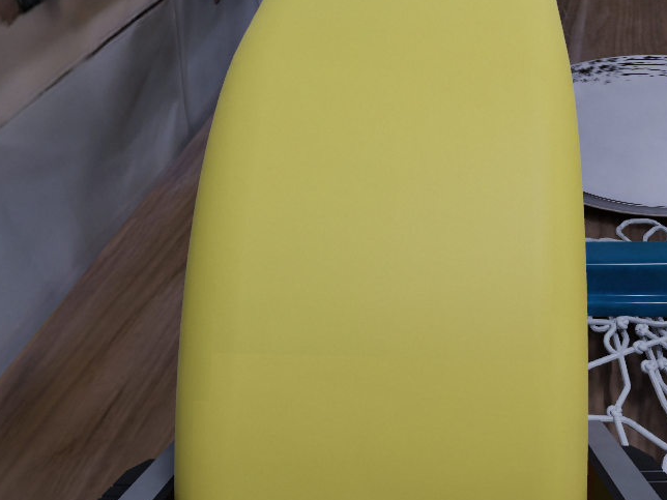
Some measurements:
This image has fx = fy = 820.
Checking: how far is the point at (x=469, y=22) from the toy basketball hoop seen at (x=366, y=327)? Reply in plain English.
Straight-line distance, the point at (x=469, y=22) to the toy basketball hoop seen at (x=366, y=327): 6.0 cm.
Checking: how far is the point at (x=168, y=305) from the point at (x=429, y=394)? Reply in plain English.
Straight-line distance, the point at (x=168, y=305) to the point at (x=429, y=394): 49.0 cm.
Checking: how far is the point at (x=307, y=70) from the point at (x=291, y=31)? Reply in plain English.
Straight-line distance, the point at (x=307, y=70) to the point at (x=291, y=31): 1.2 cm.
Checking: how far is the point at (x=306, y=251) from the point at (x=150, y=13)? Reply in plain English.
Straight-line distance, the point at (x=306, y=251) to the point at (x=150, y=13): 60.5 cm.
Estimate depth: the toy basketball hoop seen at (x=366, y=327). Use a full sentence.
The picture puts the toy basketball hoop seen at (x=366, y=327) at a depth of 11.2 cm.
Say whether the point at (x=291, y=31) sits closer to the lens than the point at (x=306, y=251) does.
nope
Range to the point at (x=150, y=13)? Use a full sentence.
The estimated depth of the point at (x=150, y=13) from the camera is 67.1 cm.
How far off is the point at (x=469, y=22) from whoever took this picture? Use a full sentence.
Measured from the camera, the point at (x=469, y=22) is 13.9 cm away.
